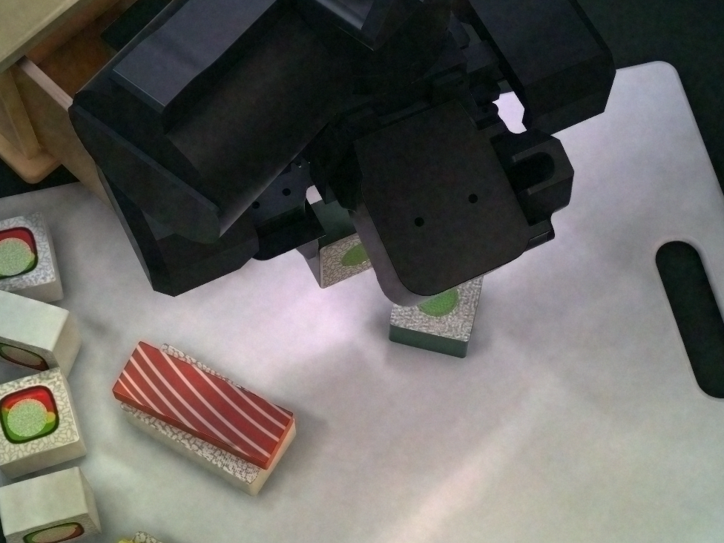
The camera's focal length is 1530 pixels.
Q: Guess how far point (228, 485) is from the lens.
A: 0.681 meters
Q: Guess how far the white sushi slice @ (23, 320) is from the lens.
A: 0.671 meters
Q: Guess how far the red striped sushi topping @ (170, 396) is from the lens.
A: 0.663 meters
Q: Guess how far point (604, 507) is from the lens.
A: 0.678 meters
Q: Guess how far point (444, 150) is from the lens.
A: 0.506 meters
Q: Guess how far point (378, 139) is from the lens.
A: 0.502 meters
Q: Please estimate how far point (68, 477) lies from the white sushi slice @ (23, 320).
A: 0.075 meters
